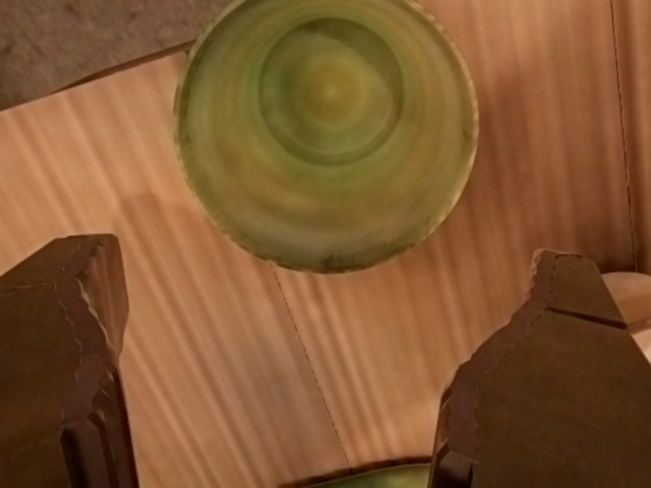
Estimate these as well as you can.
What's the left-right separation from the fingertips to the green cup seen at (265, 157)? Left 19 mm.
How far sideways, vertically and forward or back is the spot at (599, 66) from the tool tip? Right 101 mm / up 42 mm / forward 77 mm.
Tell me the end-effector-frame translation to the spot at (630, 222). Right 126 mm / down 19 mm / forward 76 mm.
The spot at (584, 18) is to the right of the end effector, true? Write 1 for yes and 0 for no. 1
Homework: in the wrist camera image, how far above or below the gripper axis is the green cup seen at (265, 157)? Up 14 mm.
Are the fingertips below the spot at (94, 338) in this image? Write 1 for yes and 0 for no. 0.
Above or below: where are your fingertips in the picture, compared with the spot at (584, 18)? Below.
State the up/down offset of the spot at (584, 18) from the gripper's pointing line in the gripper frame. Up 58 mm.
